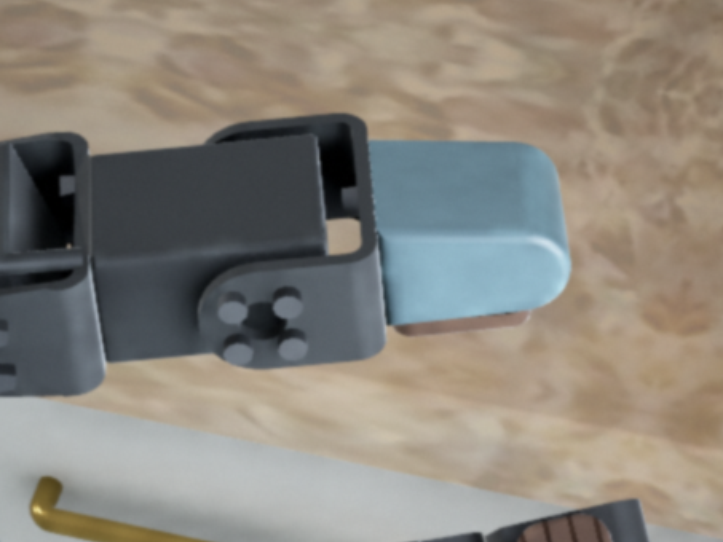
Between the point at 393,477 and the point at 268,346, the one lying at greater depth is the point at 393,477.
Out of the point at 538,196 and the point at 356,538, the one further from the camera is the point at 356,538.
Between the point at 538,196 and the point at 356,538, the distance is 72.3 centimeters.
In camera coordinates, the point at 505,172 has a depth of 53.4 centimeters.
In camera coordinates, the point at 546,279 has a depth of 52.9 centimeters.
The point at 457,251 is at a depth of 52.5 centimeters.
Between the point at 268,346 and the point at 393,477, the distance is 69.4 centimeters.
